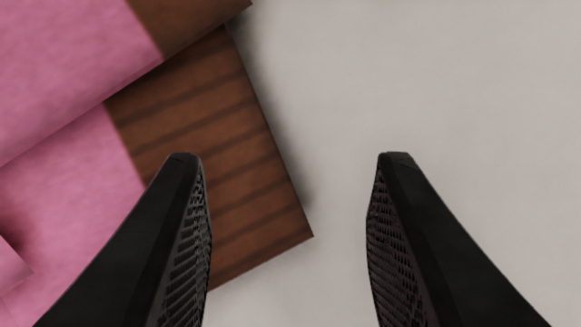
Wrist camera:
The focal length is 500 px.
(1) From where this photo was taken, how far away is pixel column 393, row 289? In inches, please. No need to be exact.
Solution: 3
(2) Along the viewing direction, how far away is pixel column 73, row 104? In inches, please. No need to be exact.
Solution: 4
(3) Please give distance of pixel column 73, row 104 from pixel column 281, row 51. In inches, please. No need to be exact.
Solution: 2
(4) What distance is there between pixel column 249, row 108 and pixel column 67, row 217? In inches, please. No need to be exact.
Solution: 2
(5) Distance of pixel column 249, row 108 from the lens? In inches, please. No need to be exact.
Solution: 5
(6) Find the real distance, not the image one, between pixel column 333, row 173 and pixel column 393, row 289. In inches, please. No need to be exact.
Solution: 2
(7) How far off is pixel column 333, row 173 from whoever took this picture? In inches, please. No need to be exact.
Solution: 5
